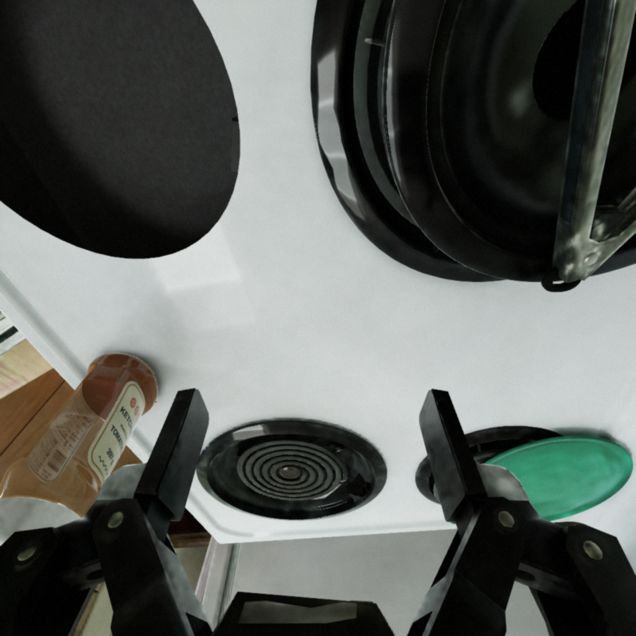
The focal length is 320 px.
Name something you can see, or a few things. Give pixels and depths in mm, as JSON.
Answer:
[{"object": "ketchup bottle", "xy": [127, 392], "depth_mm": 275}]

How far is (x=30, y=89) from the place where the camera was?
227 millimetres

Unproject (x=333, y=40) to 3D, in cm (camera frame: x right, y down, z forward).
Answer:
(0.8, -13.8, 15.9)

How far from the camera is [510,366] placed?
300mm

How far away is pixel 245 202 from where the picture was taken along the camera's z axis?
21.3cm

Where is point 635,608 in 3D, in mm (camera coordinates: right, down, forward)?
(68, 63, 69)

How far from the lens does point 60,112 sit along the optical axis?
234 mm

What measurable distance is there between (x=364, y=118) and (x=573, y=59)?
0.10m

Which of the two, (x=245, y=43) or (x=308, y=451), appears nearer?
(x=245, y=43)

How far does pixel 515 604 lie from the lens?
0.57 metres

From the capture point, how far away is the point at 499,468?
97 millimetres

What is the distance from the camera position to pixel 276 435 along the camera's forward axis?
0.42m

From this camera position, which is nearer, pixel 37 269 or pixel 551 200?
pixel 551 200

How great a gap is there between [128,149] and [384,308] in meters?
0.24

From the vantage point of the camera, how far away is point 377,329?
10.95 inches

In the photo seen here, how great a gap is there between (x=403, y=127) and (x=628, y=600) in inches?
6.11

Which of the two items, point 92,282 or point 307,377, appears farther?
point 307,377

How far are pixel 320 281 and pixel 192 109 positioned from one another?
15.3 cm
